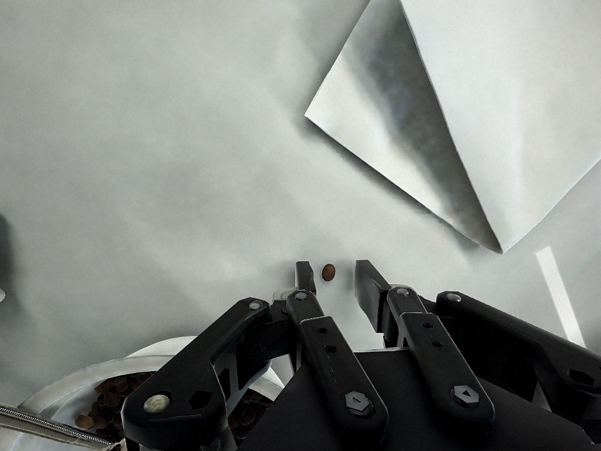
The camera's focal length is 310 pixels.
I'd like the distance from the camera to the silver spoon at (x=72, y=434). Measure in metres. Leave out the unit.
0.129
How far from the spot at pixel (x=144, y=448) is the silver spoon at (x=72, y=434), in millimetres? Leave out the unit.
90
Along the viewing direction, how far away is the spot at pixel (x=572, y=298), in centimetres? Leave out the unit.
19.7
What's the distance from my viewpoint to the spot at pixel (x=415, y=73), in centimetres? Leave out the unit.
14.7
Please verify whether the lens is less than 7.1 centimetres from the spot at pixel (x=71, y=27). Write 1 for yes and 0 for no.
0
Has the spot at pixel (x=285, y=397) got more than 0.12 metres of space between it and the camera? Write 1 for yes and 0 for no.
0
